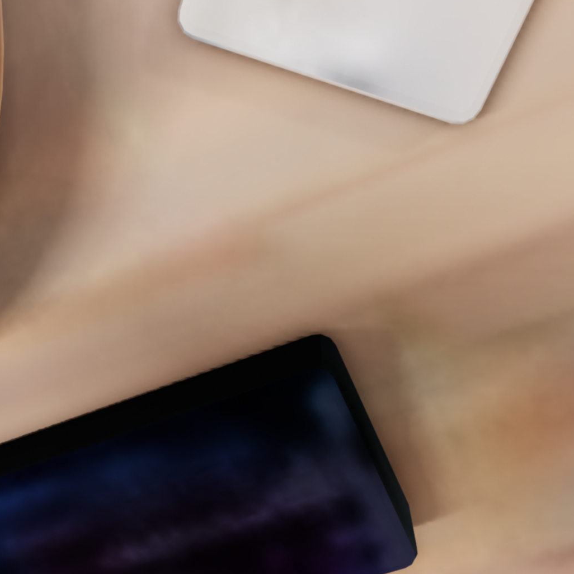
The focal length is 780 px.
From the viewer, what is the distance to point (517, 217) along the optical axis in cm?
20.6

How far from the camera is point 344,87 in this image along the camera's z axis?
183 millimetres

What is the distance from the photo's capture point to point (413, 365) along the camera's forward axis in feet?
0.72

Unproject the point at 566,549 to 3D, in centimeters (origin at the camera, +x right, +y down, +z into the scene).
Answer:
(8.4, 7.9, 23.5)

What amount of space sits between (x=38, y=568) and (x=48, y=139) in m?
0.12

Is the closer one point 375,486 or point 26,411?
point 375,486

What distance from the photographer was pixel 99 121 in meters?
0.20

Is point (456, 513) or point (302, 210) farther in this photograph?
point (456, 513)

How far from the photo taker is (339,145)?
0.20 meters

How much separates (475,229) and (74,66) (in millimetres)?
112

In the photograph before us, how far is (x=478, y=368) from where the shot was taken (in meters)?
0.22

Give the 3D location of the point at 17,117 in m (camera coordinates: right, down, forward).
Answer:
(-0.071, -0.045, 0.203)

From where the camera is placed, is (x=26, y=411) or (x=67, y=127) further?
(x=26, y=411)

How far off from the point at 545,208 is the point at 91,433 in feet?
0.44

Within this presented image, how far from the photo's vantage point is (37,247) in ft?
0.70

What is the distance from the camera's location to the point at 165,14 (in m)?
0.19

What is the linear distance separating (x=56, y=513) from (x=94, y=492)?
0.01 metres
